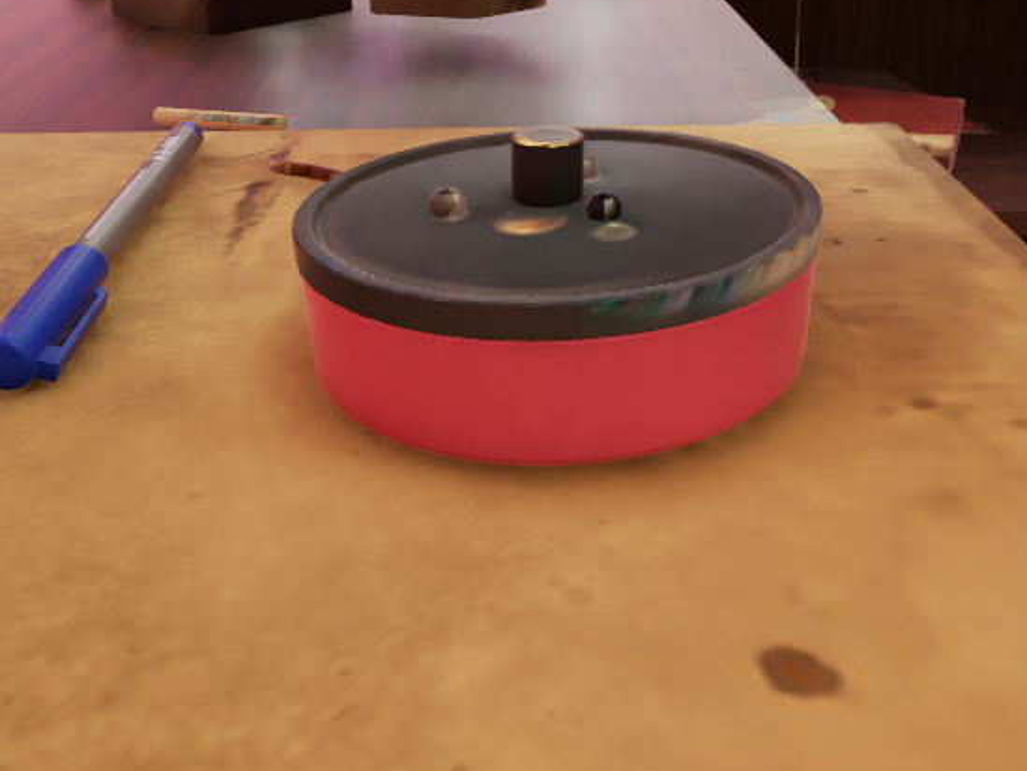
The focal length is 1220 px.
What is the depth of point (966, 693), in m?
0.13
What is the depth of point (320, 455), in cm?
18.0
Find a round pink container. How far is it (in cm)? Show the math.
Pixel: (754, 343)
Endpoints: (318, 375), (802, 357)
Size in the image = sqrt((802 - 318)^2 + (375 - 357)^2) = 484 px
Actual size ≈ 7.5 cm
Depth = focal length * actual size / size in the image = 1220 * 7.5 / 484 = 18.9 cm
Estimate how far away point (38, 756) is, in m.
0.12
